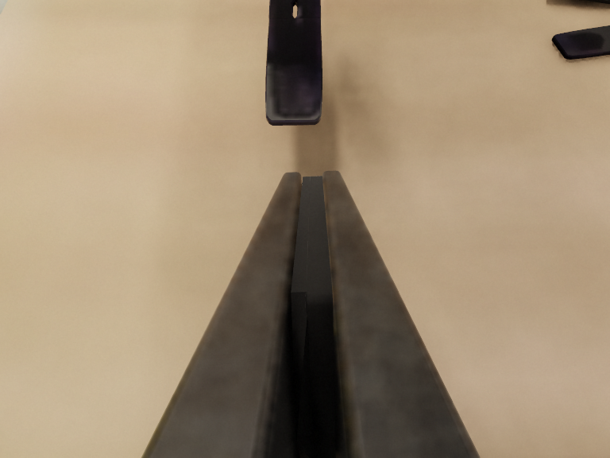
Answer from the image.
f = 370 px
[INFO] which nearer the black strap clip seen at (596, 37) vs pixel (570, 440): pixel (570, 440)
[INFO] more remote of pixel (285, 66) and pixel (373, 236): pixel (373, 236)
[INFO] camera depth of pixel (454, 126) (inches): 7.0
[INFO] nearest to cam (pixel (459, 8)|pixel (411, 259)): pixel (411, 259)
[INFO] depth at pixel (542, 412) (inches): 4.9
